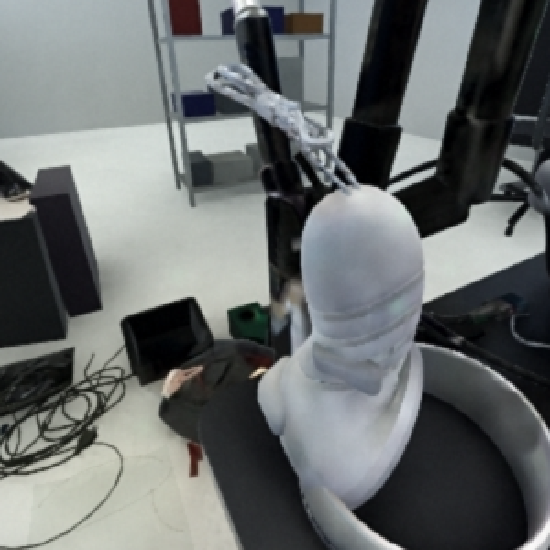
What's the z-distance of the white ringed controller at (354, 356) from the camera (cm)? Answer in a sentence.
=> From the viewpoint of this photo, the white ringed controller at (354, 356) is 12.0 cm away.
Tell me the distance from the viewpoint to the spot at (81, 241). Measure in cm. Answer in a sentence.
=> The distance from the camera to the spot at (81, 241) is 131.1 cm.
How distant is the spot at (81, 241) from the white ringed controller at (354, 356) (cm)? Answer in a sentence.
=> Taking depth into account, the white ringed controller at (354, 356) and the spot at (81, 241) are 138.6 cm apart.
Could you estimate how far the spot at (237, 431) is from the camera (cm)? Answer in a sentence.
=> Along the camera's viewing axis, the spot at (237, 431) is 18.0 cm out.
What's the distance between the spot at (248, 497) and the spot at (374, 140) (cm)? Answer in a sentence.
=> The distance of the spot at (248, 497) from the spot at (374, 140) is about 14.6 cm.
